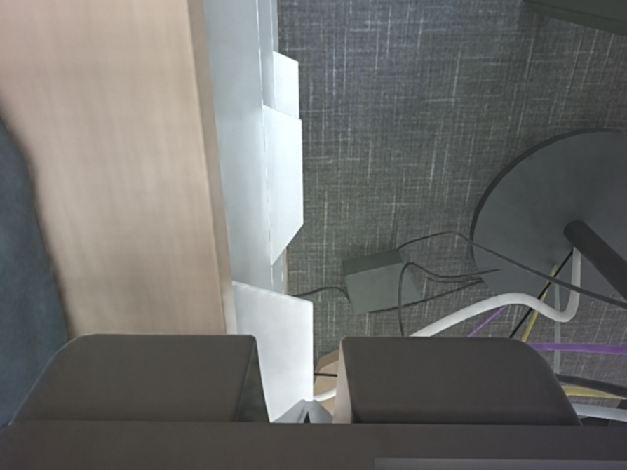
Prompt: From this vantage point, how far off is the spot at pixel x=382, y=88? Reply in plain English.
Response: That's 75.9 cm.

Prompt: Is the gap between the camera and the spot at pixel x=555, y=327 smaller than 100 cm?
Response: yes

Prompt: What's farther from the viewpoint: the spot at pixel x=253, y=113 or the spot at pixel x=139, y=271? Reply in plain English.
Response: The spot at pixel x=253, y=113 is farther.

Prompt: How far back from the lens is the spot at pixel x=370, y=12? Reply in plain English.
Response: Maybe 70.3 cm.

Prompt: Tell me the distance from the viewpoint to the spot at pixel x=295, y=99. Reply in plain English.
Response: It's about 49.9 cm away.

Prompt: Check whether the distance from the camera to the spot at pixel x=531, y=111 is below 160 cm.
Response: yes

